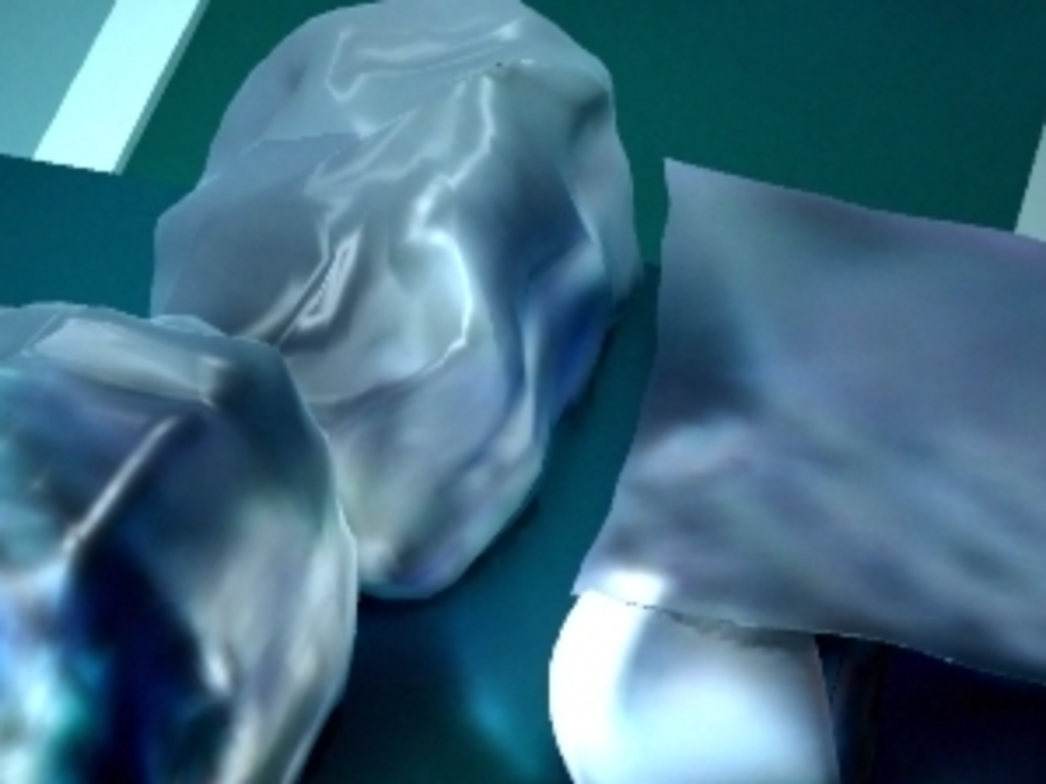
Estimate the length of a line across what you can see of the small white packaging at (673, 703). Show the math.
Real size ~ 8.8 cm
Endpoints: (552, 723), (824, 680)
Apparent size = sqrt((824 - 552)**2 + (723 - 680)**2) = 275 px
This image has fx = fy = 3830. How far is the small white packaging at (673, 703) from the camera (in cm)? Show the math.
Depth = focal length * real size / apparent size = 3830 * 8.8 / 275 = 122.6 cm
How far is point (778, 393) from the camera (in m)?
1.215
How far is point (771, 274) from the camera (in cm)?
125.6
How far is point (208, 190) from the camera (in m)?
1.274
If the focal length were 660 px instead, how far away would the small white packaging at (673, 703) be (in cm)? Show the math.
Depth = focal length * real size / apparent size = 660 * 8.8 / 275 = 21.1 cm
